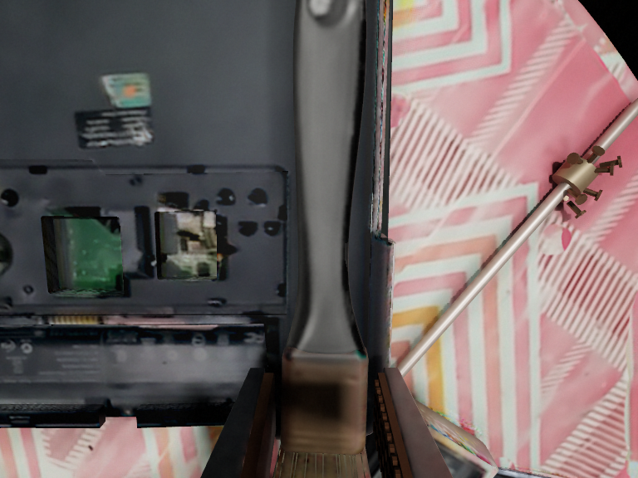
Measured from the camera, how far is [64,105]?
144 mm

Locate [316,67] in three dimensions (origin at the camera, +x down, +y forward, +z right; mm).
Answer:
(-46, 118, -1)

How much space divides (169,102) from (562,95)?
150 mm

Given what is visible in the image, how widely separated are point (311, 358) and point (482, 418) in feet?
0.369

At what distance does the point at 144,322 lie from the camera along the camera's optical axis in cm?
15.7

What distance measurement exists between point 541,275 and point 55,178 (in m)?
0.191

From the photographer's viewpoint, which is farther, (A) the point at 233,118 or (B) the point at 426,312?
(B) the point at 426,312

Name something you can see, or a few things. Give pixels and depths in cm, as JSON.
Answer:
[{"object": "paint brush", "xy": [308, 404], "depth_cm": 13.2}]

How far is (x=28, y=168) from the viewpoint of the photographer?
0.149 meters

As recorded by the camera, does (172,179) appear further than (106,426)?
No

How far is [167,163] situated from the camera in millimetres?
148

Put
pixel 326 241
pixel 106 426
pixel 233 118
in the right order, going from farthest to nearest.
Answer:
pixel 106 426 → pixel 233 118 → pixel 326 241

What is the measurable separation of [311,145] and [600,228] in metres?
0.137

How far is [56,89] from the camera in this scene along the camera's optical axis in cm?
14.4

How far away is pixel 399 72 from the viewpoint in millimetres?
175

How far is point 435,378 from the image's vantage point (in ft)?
0.643

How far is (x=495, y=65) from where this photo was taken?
174 mm

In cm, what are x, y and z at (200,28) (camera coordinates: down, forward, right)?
(-6.7, 14.1, -3.8)
